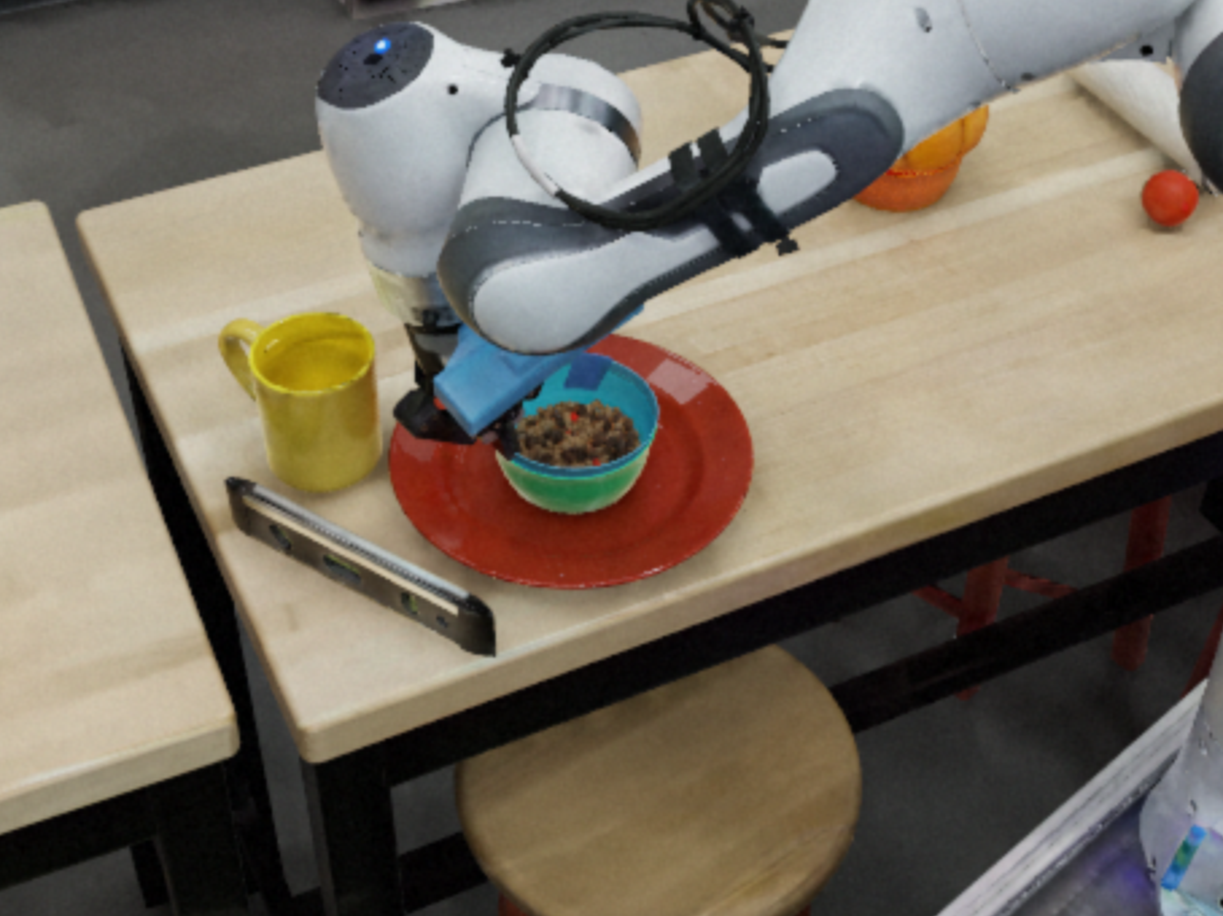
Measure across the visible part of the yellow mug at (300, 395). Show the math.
Physical size ~ 12.6 cm
Endpoints: (294, 315), (309, 492)
Size in pixels = sqrt((309 - 294)**2 + (492 - 315)**2) = 178 px
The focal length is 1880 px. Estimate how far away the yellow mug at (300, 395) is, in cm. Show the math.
Depth = focal length * physical size / size in pixels = 1880 * 12.6 / 178 = 133.1 cm
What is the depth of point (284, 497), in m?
1.276
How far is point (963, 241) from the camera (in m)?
1.564
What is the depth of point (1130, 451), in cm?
140.6
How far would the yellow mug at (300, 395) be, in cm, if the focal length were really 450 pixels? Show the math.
Depth = focal length * physical size / size in pixels = 450 * 12.6 / 178 = 31.9 cm
